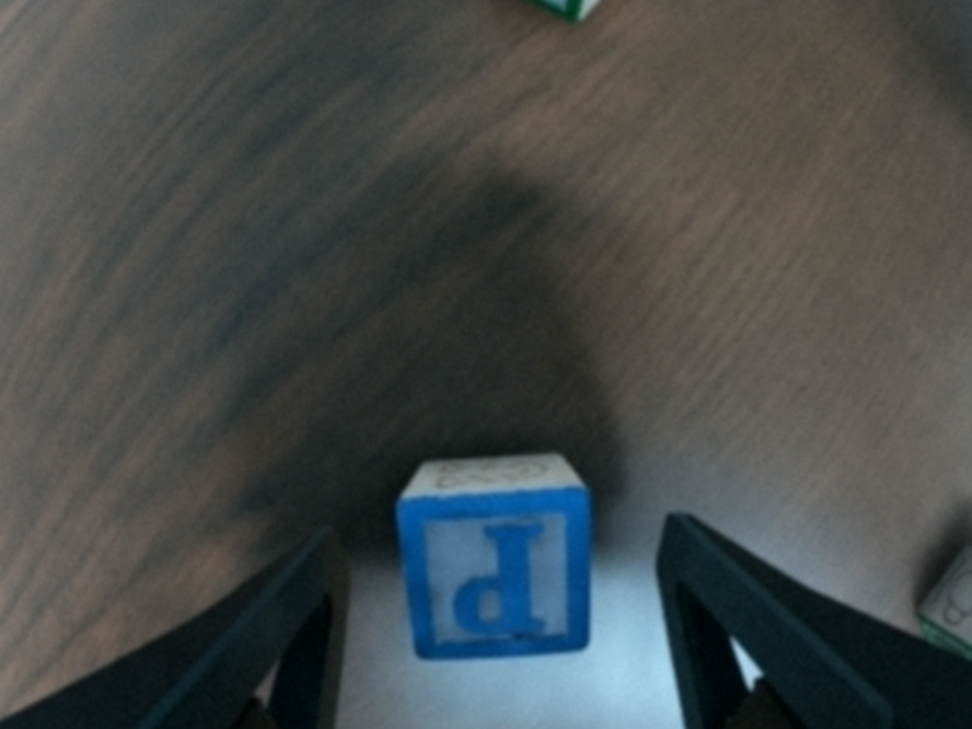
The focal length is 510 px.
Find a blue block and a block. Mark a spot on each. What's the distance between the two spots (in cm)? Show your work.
Blue block: at (479, 527), depth ≈ 7.8 cm
Block: at (961, 617), depth ≈ 8.9 cm
Offset across the image ≈ 14.8 cm
Depth offset = 8.9 - 7.8 = 1.1 cm
Distance = √(offset across the image² + depth offset²) = √(14.8² + 1.1²) = 14.8 cm
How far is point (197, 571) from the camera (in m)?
0.110
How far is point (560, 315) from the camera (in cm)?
10.5
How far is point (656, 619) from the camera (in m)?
0.109
